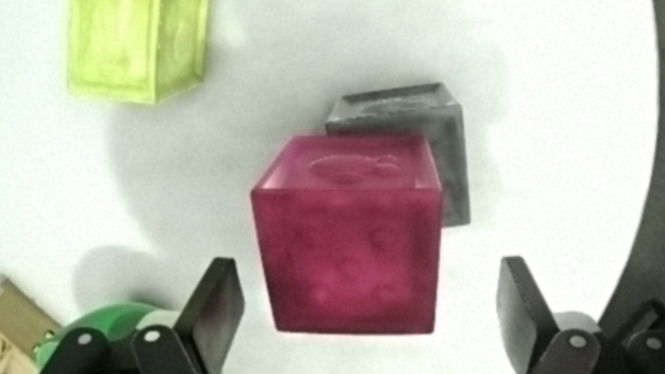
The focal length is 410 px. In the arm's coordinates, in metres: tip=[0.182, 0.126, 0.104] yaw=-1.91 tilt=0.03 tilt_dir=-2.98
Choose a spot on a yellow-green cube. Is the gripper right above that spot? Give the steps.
Yellow-green cube: pixel (120, 24)
Spot straight below the gripper: (373, 217)
Error right in the picture: about -0.109 m
Error up in the picture: about 0.086 m
Picture right, in the arm's axes = (cos(yaw), sin(yaw)) = (cos(-1.91), sin(-1.91)) = (-0.333, -0.943)
Picture up, in the arm's axes = (-sin(yaw), cos(yaw)) = (0.943, -0.333)
Move = error right * picture right + error up * picture up = -0.109 * (-0.333, -0.943) + 0.086 * (0.943, -0.333) = (0.117, 0.074) m
New position = tip + move = (0.182, 0.126) + (0.117, 0.074) = (0.299, 0.200) m
Distance to move = sqrt(0.117^2 + 0.074^2) = 0.138 m
Lined up (within 0.02 m)? 0.138 >= 0.02, so no
